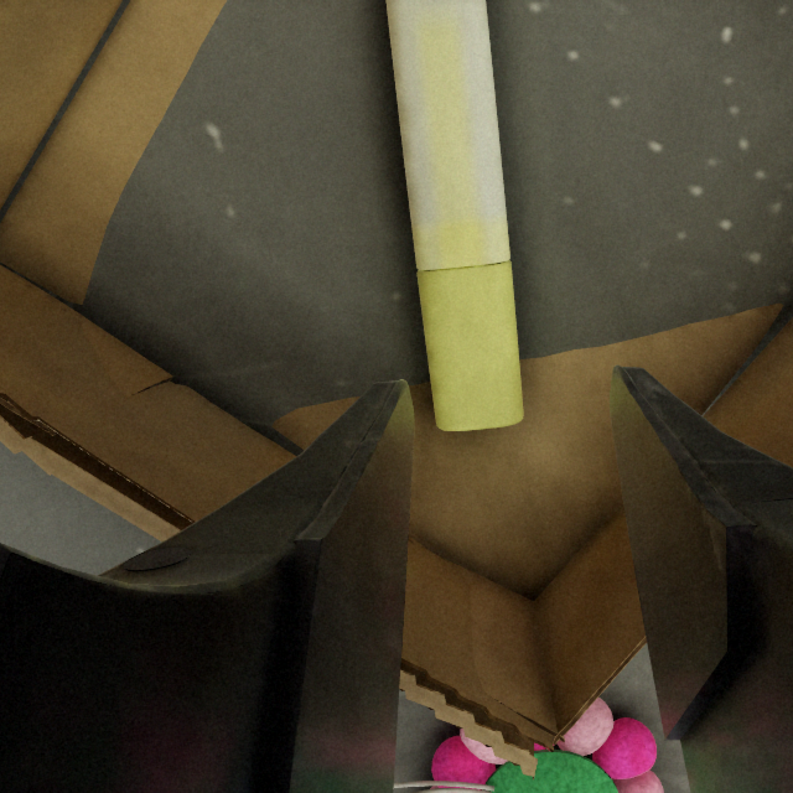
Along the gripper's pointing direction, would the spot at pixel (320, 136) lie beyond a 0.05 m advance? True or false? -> True
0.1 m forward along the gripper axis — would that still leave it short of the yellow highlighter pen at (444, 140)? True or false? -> False
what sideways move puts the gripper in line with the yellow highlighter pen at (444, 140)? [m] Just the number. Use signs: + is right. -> -0.010
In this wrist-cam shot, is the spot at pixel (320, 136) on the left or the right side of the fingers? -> left
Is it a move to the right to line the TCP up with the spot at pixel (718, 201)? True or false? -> True
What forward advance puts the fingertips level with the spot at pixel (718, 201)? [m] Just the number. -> 0.081
